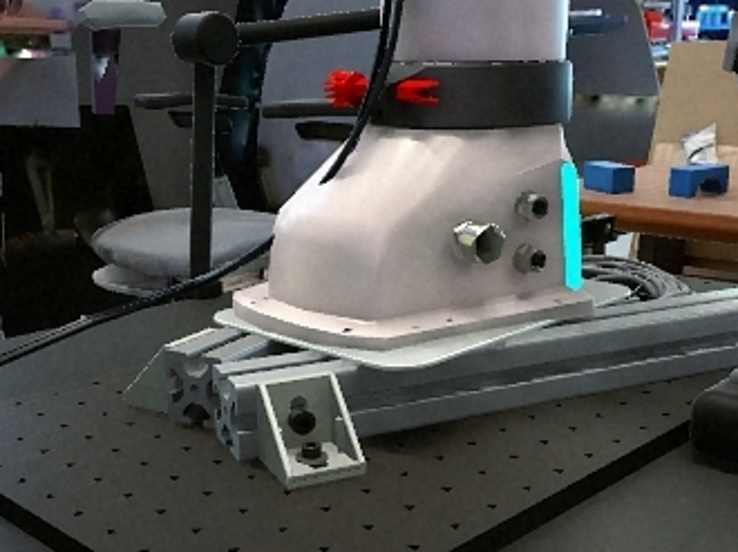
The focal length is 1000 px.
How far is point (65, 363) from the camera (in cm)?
69.1
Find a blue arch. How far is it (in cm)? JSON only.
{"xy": [687, 184], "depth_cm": 104.2}
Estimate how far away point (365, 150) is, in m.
0.56
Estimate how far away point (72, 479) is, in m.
0.47
